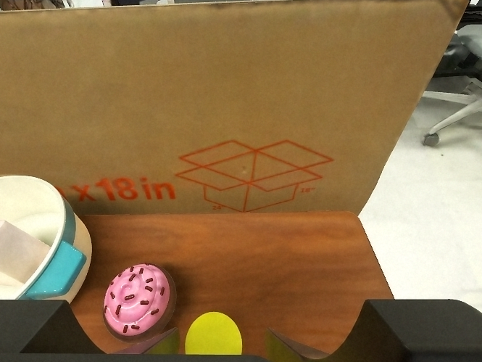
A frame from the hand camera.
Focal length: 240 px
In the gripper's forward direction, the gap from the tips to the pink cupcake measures 0.5 inches.
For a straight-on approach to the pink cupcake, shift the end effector 2.1 inches left and 0.6 inches up.
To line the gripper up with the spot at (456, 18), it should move 6.1 inches right and 7.2 inches up.
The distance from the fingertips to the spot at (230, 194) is 5.8 inches.
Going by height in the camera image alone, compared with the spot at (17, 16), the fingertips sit lower.
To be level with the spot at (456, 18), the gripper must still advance 3.3 inches.
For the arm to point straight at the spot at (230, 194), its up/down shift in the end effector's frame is 1.2 inches up.
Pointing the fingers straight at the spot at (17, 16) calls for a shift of 5.5 inches left and 7.3 inches up.
